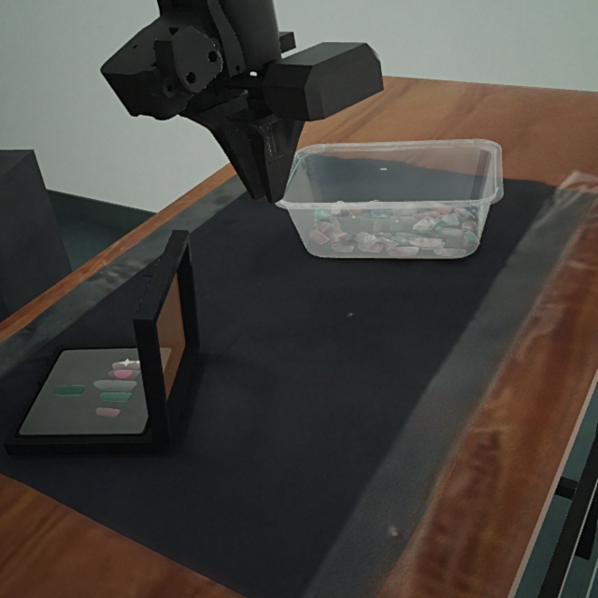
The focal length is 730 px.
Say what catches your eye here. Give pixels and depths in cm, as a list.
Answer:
- black display box (55, 429): 42.6 cm
- long pale press-on nail (98, 385): 45.3 cm
- clear plastic tub (448, 174): 60.5 cm

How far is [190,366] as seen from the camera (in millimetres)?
462

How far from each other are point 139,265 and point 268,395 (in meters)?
0.203

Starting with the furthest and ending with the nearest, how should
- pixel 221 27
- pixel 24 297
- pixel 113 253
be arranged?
pixel 24 297
pixel 113 253
pixel 221 27

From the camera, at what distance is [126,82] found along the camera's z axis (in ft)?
1.308

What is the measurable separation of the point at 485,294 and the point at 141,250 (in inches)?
11.24

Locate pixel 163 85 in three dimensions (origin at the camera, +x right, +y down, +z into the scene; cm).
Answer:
(-7.1, -11.2, 38.2)

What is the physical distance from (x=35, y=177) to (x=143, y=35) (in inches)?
18.99

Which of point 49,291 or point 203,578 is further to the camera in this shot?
point 49,291

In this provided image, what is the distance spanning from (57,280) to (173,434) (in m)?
0.545

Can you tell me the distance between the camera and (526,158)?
693mm

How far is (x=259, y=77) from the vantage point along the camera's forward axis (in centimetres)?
43.5

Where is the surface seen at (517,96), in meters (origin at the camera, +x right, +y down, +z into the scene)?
(0.249, -0.230, 0.830)

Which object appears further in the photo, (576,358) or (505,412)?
(576,358)

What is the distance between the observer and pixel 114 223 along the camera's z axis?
228.1cm

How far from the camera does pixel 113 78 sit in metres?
0.405

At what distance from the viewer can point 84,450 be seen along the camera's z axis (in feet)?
1.372

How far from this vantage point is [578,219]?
58.9 centimetres
